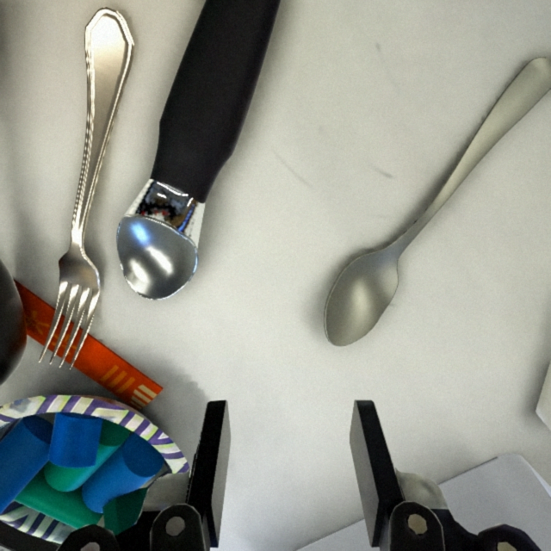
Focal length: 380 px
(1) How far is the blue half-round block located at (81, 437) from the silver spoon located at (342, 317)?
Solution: 170 millimeters
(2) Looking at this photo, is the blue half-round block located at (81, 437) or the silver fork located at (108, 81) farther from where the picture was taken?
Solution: the blue half-round block
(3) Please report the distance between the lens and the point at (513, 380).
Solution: 266 millimeters
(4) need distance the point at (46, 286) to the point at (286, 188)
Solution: 156 millimeters
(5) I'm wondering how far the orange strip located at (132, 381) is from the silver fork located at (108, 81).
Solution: 182 millimeters
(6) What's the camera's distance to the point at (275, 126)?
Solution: 195 millimeters
